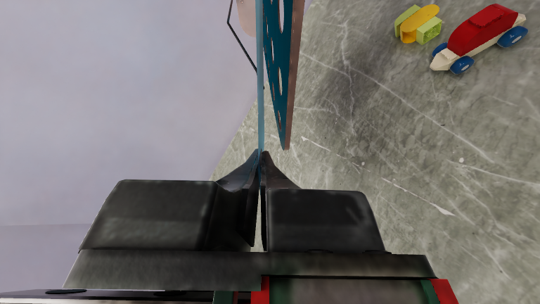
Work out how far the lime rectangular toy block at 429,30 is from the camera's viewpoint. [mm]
341
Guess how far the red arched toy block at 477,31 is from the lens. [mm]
260
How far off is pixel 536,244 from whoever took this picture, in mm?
217
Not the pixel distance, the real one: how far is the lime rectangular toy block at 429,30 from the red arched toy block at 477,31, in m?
0.10
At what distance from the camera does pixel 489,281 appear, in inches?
9
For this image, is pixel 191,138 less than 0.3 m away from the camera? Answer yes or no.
No
